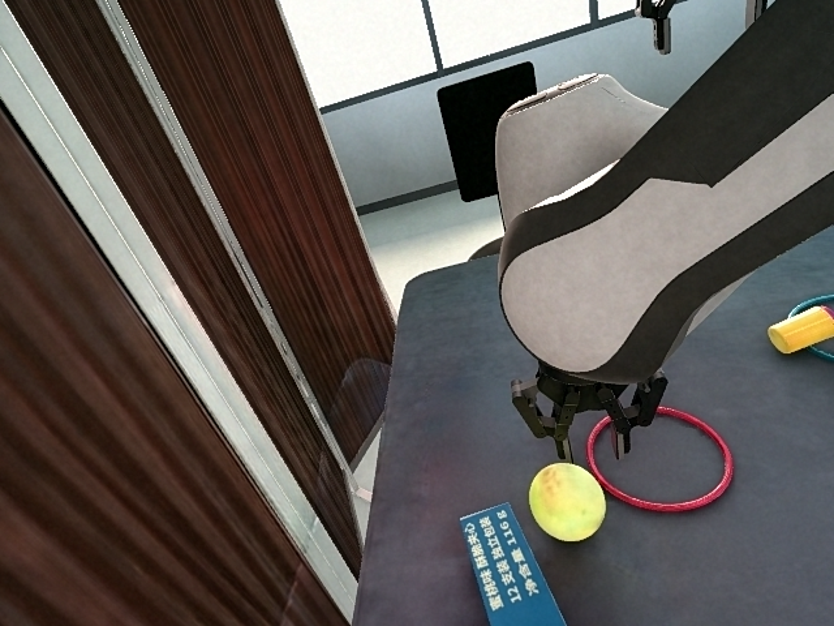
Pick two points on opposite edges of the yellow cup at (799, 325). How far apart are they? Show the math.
Actual size ≈ 3.5 cm
Opposite edges: (795, 315), (808, 345)
Size in pixels = √((808 - 795)² + (345 - 315)²) = 33 px
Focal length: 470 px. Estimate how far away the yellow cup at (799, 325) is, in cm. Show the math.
Distance from the camera = focal length · actual size / size in pixels = 470 · 3.5 / 33 = 49.8 cm
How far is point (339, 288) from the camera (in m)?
1.44
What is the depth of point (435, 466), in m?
0.55
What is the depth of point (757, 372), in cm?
53.3
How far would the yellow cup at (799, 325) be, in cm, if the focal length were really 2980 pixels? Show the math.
Distance from the camera = focal length · actual size / size in pixels = 2980 · 3.5 / 33 = 316.1 cm
